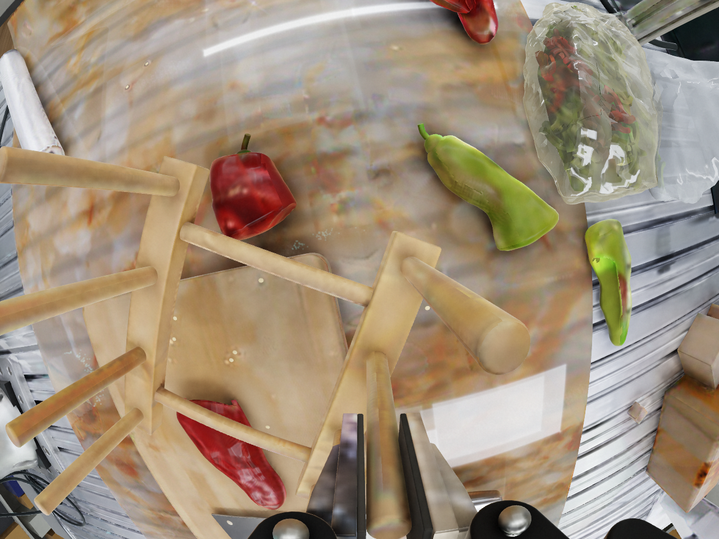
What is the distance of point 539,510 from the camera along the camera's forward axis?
10.05 inches

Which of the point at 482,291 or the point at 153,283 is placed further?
the point at 482,291

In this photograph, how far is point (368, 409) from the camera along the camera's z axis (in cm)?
9.1

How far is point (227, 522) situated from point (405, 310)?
306 mm

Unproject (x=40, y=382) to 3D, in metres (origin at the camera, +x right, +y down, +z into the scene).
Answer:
(-0.424, 0.150, 0.243)

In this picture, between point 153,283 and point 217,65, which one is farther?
point 217,65

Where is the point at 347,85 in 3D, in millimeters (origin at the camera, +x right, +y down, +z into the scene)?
(-8, -133, 200)

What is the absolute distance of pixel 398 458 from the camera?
6.6cm

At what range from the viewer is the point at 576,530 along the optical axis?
0.879 ft

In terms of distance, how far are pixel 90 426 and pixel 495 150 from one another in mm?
508

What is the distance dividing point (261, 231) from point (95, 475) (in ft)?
1.544

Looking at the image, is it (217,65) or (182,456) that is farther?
(182,456)

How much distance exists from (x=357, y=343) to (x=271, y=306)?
93 mm

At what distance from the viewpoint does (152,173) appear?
104mm

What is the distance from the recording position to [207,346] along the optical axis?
21.0 centimetres

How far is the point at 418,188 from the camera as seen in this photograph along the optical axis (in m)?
0.210

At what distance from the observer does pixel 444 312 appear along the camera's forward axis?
61mm
